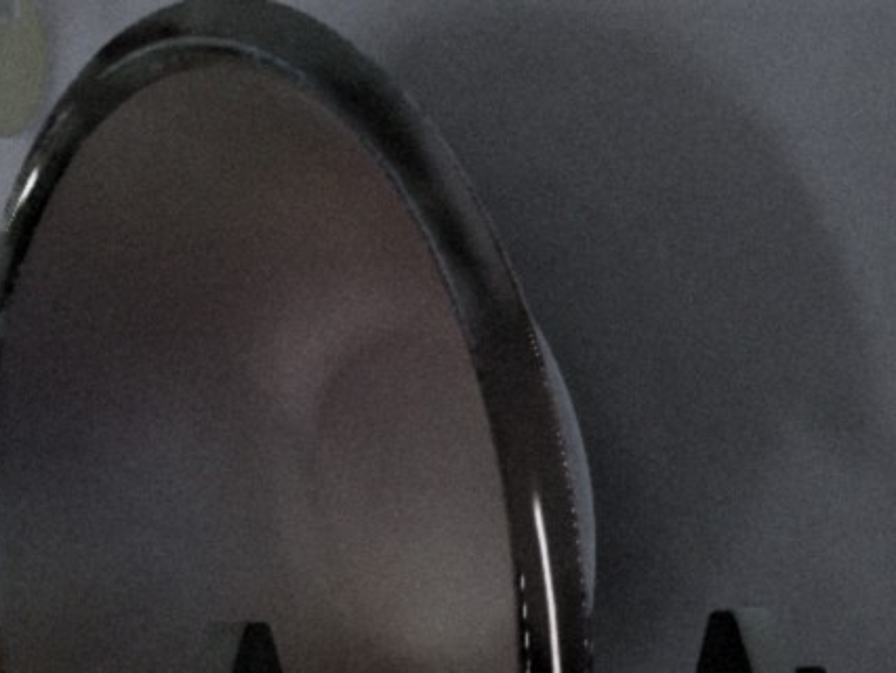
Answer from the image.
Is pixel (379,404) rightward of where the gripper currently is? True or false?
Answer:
false
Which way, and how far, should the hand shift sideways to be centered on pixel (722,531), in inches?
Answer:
1.7 inches right
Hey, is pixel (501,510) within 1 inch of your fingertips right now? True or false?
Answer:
false
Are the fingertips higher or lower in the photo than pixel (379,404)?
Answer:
lower
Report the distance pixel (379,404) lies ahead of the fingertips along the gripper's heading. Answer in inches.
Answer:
4.0 inches
